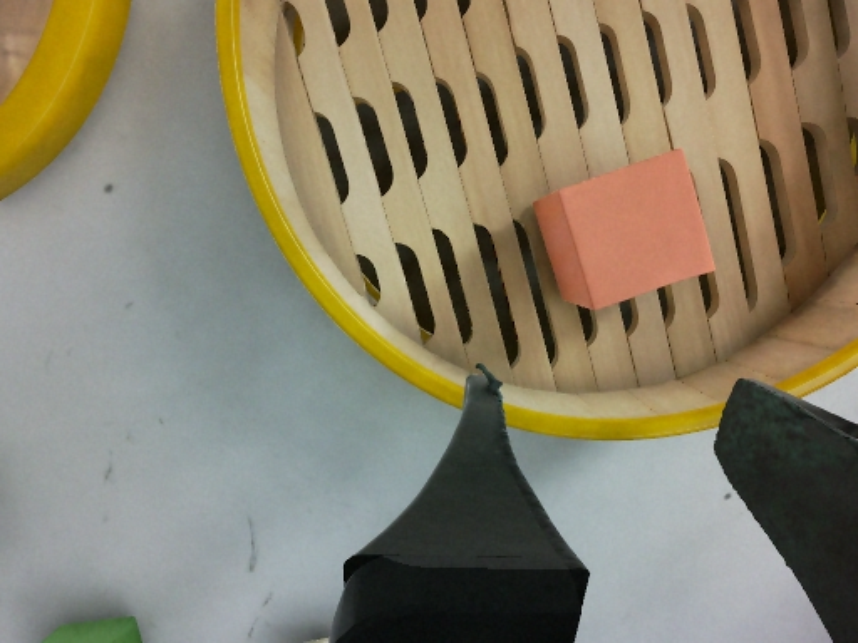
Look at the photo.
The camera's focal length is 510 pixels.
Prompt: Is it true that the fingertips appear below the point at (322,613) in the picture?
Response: No

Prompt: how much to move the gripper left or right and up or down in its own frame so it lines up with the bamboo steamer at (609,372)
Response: Right: 2.2 centimeters, down: 2.3 centimeters

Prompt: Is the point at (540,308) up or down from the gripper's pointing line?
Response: Down

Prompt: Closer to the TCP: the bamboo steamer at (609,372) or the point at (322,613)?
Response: The bamboo steamer at (609,372)

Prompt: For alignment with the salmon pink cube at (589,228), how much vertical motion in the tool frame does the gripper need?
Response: Up: 3.4 centimeters

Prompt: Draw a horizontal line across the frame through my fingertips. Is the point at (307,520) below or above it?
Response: Below

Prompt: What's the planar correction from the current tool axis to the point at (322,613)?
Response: Left: 8.8 centimeters, down: 14.0 centimeters

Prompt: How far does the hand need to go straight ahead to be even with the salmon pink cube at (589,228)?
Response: 3.6 centimeters

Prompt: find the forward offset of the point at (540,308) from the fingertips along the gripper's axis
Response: 8.7 centimeters

